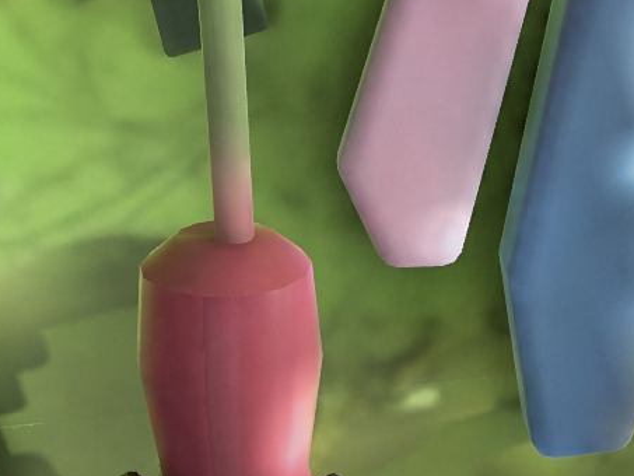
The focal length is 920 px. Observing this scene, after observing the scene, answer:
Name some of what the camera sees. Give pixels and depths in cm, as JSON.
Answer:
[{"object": "small red handled screwdriver", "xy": [242, 471], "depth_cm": 6.7}]

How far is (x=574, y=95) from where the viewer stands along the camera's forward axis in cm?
12.2

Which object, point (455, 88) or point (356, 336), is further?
point (356, 336)

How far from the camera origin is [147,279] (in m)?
0.064

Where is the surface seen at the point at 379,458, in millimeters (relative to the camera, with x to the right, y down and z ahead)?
(11, 39, 163)

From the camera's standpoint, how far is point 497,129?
0.459 feet

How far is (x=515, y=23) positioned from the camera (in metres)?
0.118

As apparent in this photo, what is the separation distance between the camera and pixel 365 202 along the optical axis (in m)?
0.128

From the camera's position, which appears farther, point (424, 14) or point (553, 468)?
point (553, 468)

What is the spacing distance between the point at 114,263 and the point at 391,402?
5.2 cm

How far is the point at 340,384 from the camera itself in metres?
0.157

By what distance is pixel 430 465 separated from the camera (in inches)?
6.44

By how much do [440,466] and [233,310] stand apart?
0.111 metres

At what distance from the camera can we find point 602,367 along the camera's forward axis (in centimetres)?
13.9

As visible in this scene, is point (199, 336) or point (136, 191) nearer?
point (199, 336)

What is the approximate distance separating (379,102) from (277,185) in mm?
27

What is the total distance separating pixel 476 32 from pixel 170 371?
7.1cm

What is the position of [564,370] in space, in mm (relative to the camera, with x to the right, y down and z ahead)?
(37, 20, 139)
